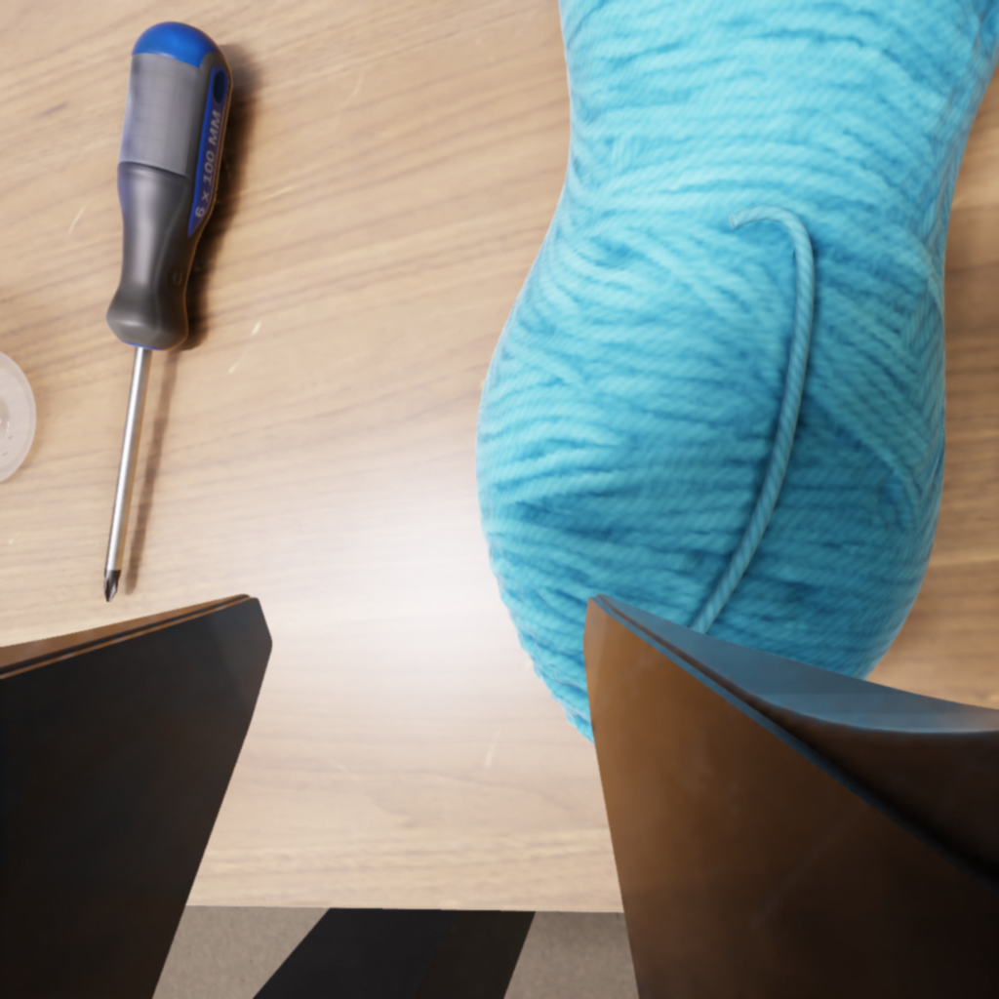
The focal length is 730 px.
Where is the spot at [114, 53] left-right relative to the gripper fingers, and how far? Left: 14.4 cm
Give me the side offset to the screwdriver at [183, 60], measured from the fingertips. Left: 9.7 cm
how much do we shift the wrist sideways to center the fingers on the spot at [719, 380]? Right: 5.6 cm
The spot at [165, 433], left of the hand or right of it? Left
